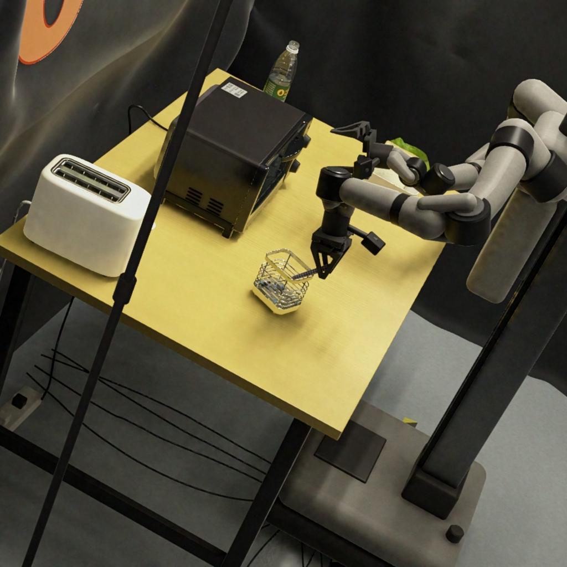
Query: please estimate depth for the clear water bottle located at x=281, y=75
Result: 3.23 m
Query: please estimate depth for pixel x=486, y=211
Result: 2.27 m
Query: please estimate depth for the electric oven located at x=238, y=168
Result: 2.70 m
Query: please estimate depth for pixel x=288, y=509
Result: 3.03 m
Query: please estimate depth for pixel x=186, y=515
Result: 3.05 m
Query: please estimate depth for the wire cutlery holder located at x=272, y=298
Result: 2.61 m
